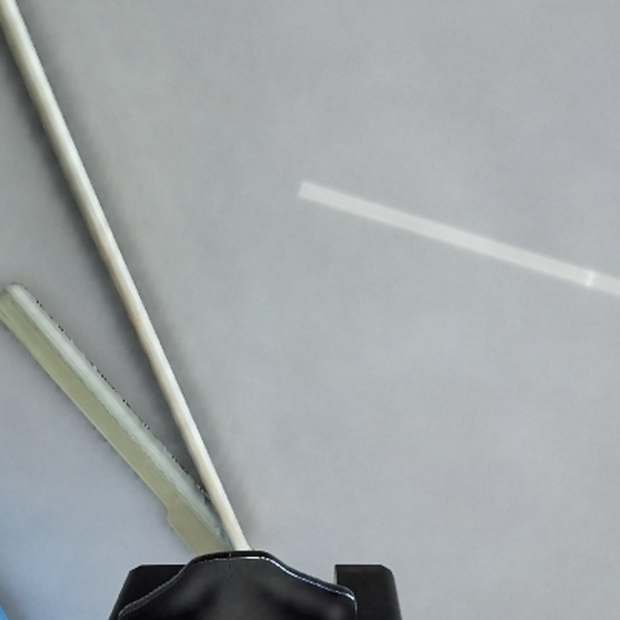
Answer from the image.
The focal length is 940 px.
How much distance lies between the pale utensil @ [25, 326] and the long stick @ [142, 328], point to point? About 3.5 centimeters.
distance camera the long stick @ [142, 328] About 27.5 centimeters.
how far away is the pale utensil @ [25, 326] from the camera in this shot About 27.9 centimeters.
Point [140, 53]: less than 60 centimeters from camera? Yes.
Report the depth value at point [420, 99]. About 26.8 centimeters.
